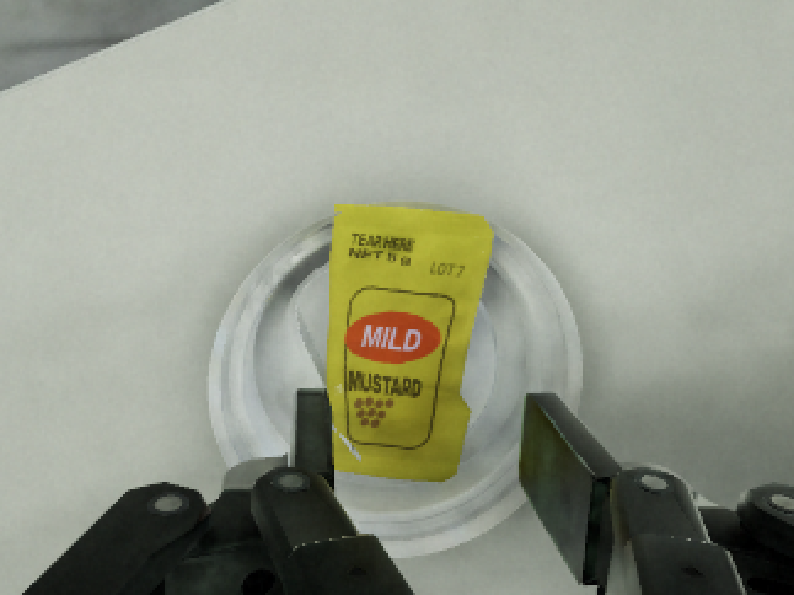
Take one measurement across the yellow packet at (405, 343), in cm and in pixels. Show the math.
Actual span ≈ 3.5 cm
Edge pixels: (327, 335), (466, 350)
Span in pixels = √((466 - 327)² + (350 - 335)²) = 140 px
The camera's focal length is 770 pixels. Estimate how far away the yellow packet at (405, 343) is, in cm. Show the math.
Distance from the camera = focal length · actual span / span in pixels = 770 · 3.5 / 140 = 19.2 cm
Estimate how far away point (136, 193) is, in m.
0.193
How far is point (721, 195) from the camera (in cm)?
20.0
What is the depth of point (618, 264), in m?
0.203
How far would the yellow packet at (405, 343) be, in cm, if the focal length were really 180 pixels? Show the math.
Distance from the camera = focal length · actual span / span in pixels = 180 · 3.5 / 140 = 4.5 cm
